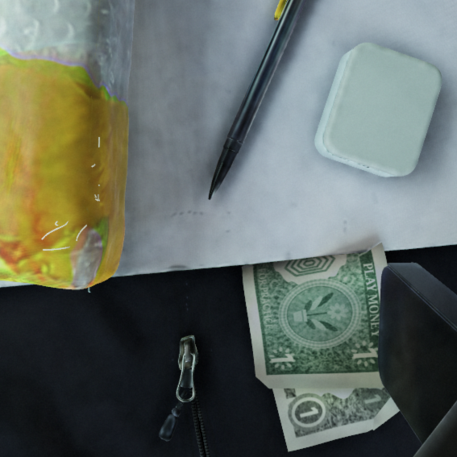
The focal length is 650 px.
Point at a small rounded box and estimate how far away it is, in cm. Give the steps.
Pixel: (366, 126)
Edges: (359, 169), (398, 52)
Span in the image = sqrt((398 - 359)^2 + (169 - 52)^2) = 123 px
Physical span ≈ 5.4 cm
Depth = focal length * physical span / span in the image = 650 * 5.4 / 123 = 28.5 cm
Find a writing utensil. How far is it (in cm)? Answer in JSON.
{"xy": [293, 10], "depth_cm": 29.7}
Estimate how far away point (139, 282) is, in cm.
30.5
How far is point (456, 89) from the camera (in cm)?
30.6
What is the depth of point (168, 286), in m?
0.308
